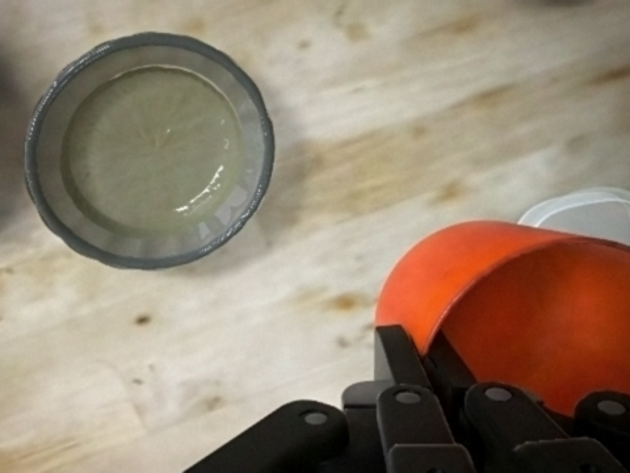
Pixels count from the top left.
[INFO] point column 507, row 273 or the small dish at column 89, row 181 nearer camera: point column 507, row 273
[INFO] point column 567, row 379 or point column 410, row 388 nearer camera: point column 410, row 388
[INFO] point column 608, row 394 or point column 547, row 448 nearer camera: point column 547, row 448
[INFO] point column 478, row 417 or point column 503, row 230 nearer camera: point column 478, row 417
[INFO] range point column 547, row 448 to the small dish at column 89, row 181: 215 mm
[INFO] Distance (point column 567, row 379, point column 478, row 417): 92 mm
